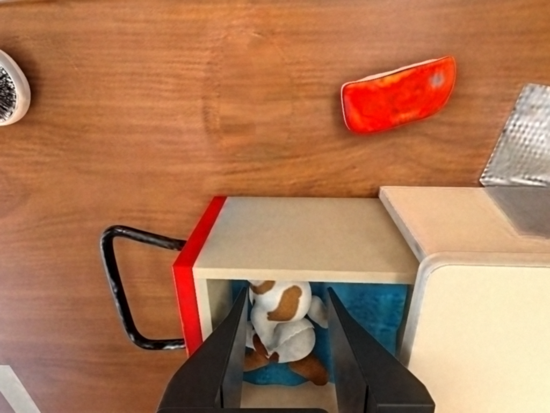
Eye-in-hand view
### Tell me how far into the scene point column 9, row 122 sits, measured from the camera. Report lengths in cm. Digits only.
19.2

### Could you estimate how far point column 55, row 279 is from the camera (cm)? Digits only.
26.2

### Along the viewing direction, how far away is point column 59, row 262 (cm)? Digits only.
25.4

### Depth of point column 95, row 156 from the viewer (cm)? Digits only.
21.5

